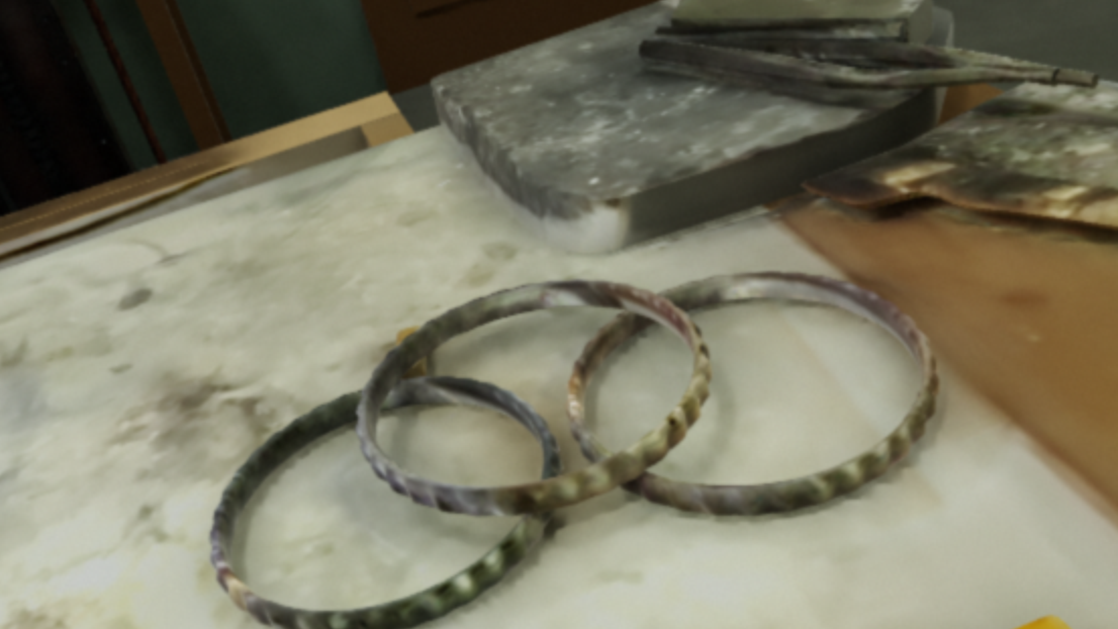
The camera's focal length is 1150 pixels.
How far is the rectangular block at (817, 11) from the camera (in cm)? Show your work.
True size ~ 6.9 cm
Opposite edges: (677, 5), (931, 16)
Size in pixels = sqrt((931 - 677)**2 + (16 - 5)**2) = 254 px
Depth = focal length * true size / size in pixels = 1150 * 6.9 / 254 = 31.2 cm
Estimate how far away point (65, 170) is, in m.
1.143
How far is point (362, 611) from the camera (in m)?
0.175
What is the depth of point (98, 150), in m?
1.143
